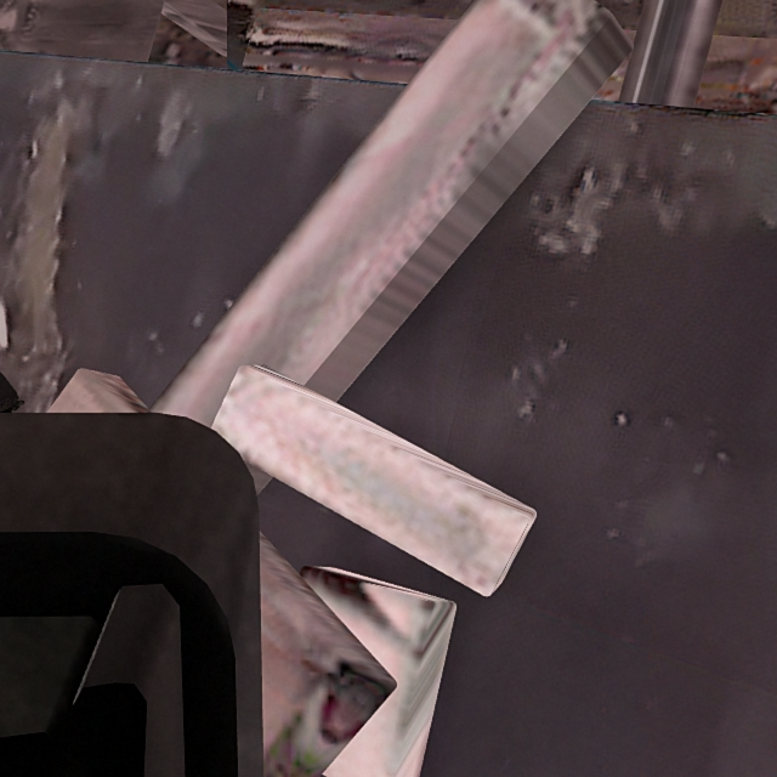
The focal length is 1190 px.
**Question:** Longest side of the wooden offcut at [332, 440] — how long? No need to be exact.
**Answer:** 11 centimeters

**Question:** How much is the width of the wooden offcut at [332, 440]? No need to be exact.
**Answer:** 3 centimeters

